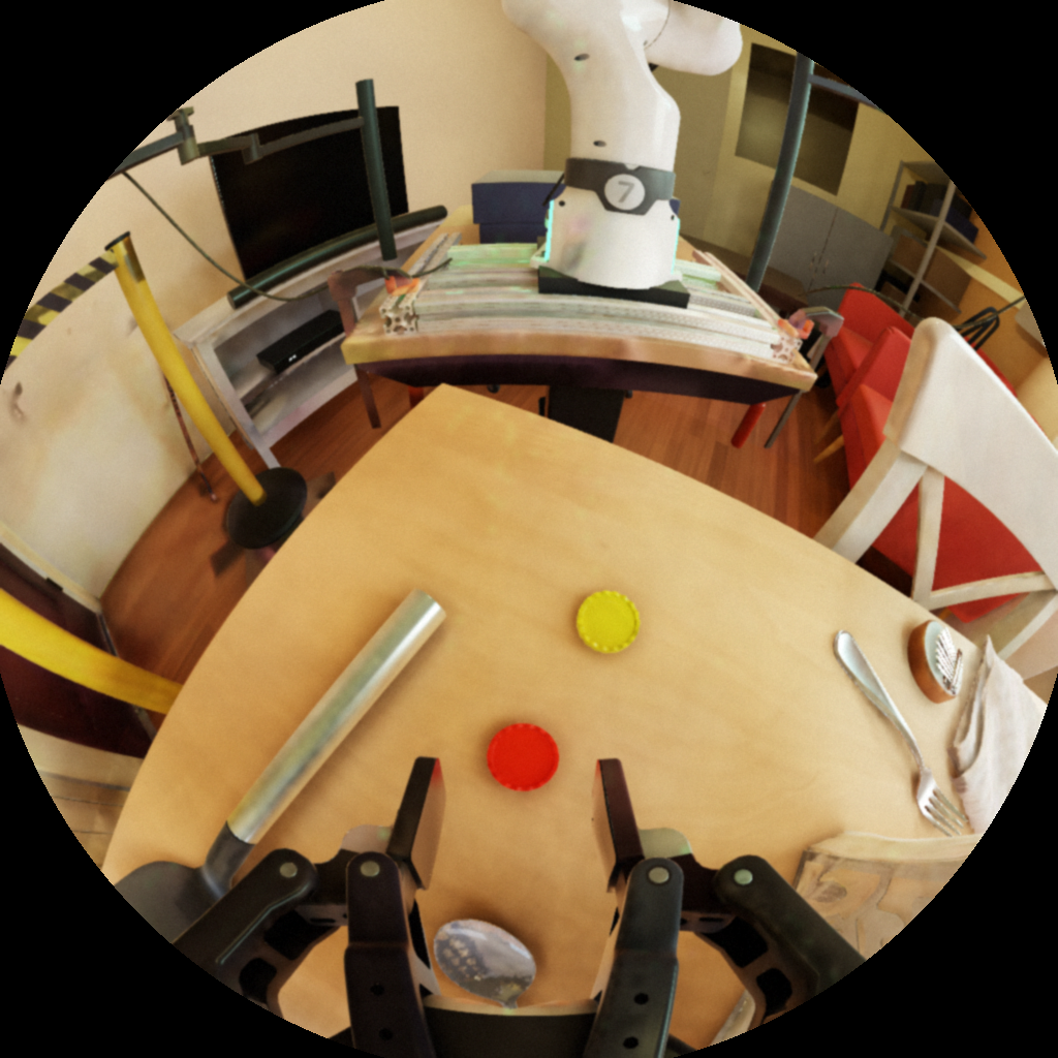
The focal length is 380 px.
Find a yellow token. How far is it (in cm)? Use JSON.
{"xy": [605, 614], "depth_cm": 18.3}
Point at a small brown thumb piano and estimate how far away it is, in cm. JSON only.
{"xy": [929, 636], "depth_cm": 15.2}
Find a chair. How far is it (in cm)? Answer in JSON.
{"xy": [928, 400], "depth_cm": 13.0}
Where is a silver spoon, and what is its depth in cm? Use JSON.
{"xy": [462, 951], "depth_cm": 8.8}
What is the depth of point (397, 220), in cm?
98.4
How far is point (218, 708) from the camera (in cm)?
14.6
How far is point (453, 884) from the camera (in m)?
0.11
